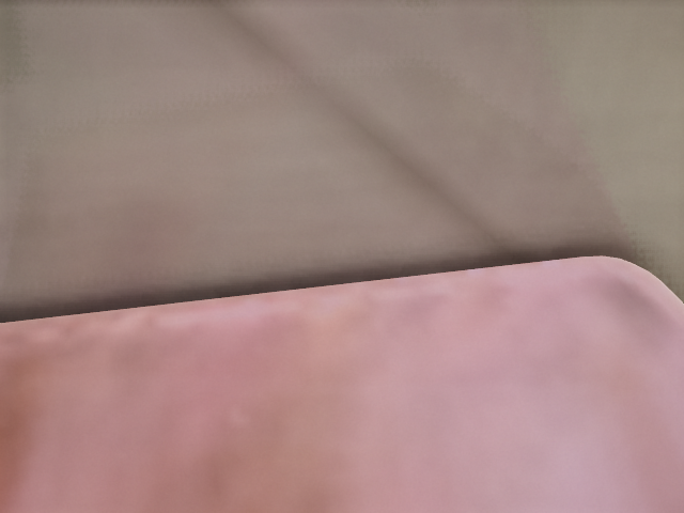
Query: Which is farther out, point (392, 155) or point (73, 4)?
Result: Point (392, 155)
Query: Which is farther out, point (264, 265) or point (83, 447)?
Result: Point (264, 265)
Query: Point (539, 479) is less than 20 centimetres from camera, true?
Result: Yes
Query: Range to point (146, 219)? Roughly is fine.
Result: 11 centimetres
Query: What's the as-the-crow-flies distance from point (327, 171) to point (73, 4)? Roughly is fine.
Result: 4 centimetres
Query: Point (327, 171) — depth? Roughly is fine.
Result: 11 centimetres
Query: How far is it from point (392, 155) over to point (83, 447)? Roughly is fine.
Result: 5 centimetres
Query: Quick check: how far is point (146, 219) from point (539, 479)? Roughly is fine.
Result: 6 centimetres
